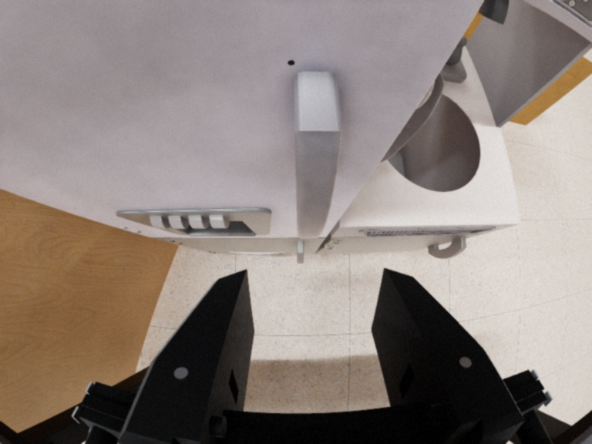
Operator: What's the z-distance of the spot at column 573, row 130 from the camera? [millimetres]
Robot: 810
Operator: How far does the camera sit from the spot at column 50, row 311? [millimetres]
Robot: 304
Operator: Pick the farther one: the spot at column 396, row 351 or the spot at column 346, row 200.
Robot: spot at column 346, row 200
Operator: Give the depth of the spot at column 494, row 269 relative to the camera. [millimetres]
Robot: 706
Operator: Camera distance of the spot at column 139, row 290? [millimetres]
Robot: 584
